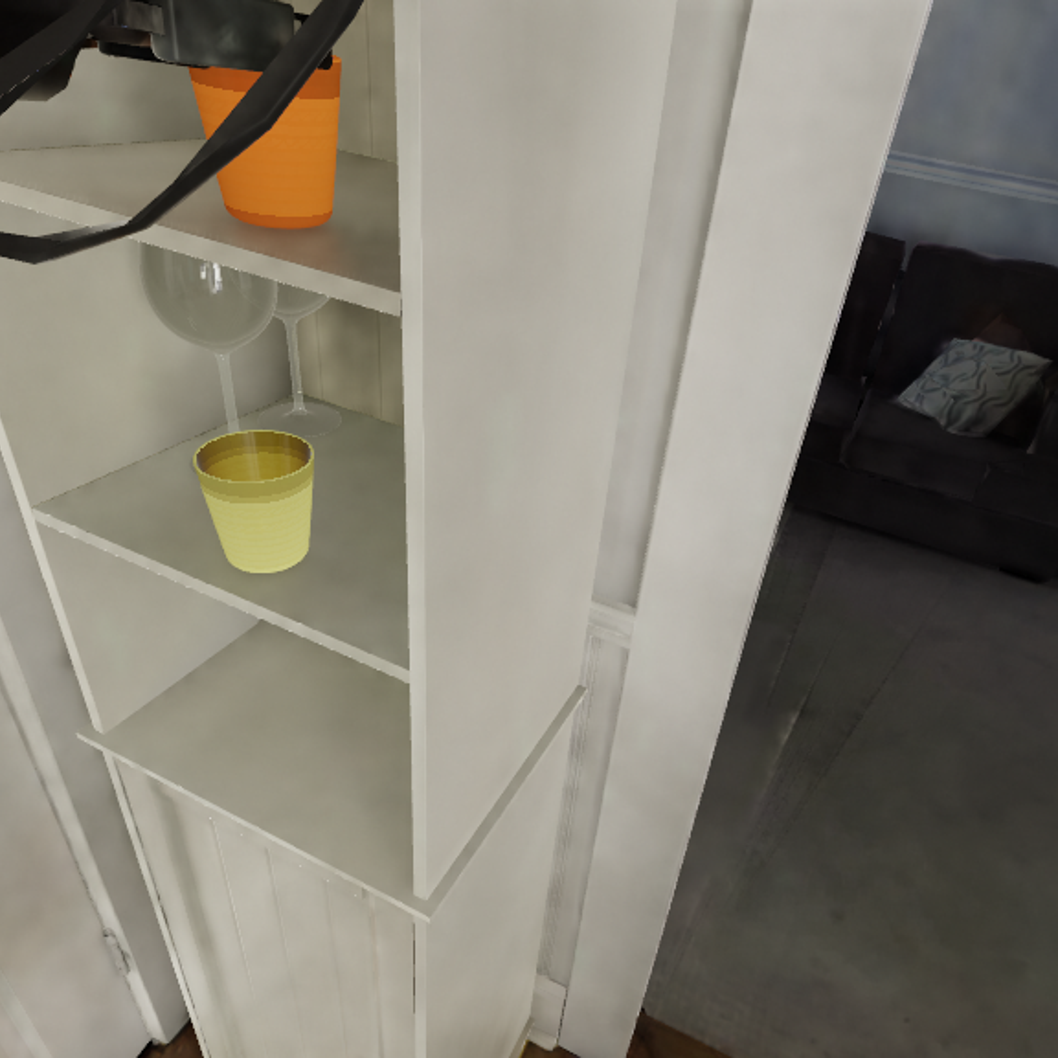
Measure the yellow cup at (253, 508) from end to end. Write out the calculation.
Real size: about 10.5 cm
Edges: (253, 429), (253, 572)
Size in pixels = 572 - 429 = 143 px
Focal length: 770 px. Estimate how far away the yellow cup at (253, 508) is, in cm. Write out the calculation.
Depth = focal length * real size / size in pixels = 770 * 10.5 / 143 = 56.5 cm
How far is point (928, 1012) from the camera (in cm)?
145.2
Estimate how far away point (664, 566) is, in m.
0.770
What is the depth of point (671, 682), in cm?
83.6
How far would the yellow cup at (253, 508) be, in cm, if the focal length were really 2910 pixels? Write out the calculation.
Depth = focal length * real size / size in pixels = 2910 * 10.5 / 143 = 213.7 cm
